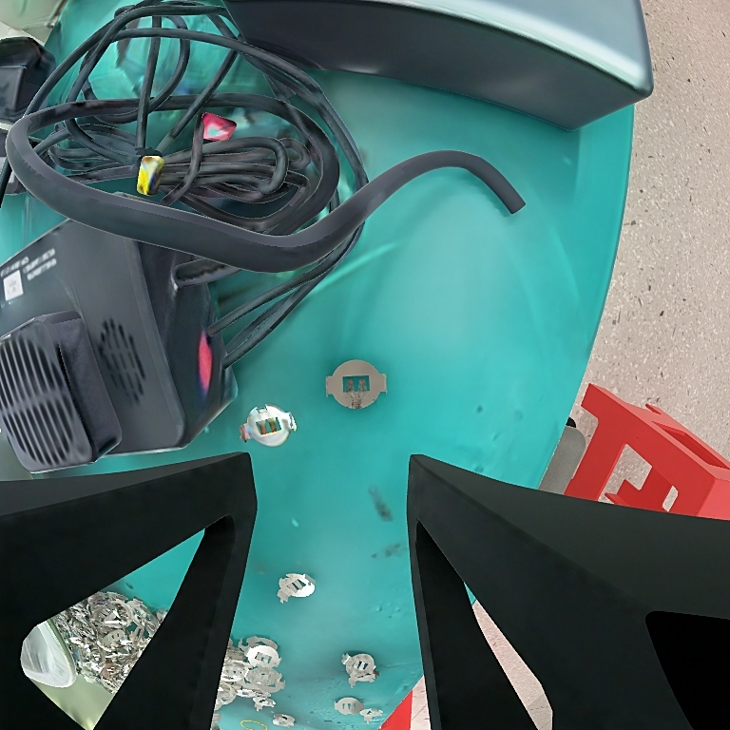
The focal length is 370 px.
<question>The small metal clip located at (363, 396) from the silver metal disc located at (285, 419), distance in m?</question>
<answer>0.033</answer>
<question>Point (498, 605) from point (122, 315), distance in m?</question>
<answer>0.101</answer>
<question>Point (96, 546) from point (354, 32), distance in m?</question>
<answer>0.128</answer>
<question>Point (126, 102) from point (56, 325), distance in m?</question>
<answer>0.080</answer>
